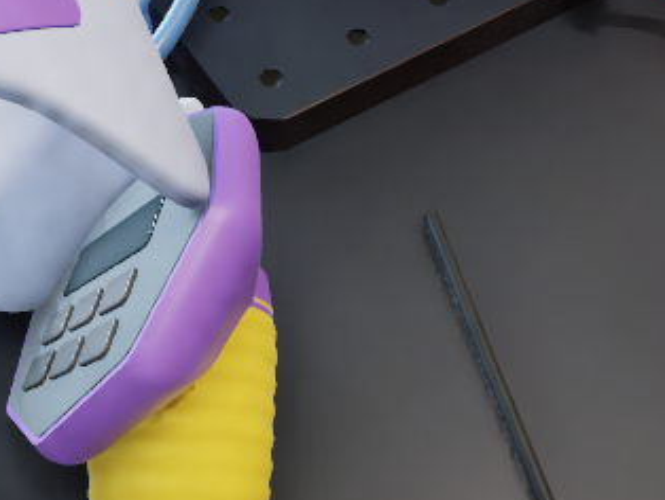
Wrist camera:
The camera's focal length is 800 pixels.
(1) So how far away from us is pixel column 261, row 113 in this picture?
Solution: 0.191 m.
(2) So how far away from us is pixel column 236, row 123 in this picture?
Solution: 0.136 m.
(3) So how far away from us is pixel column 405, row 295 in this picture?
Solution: 0.183 m.
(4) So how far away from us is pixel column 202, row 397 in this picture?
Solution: 0.130 m.
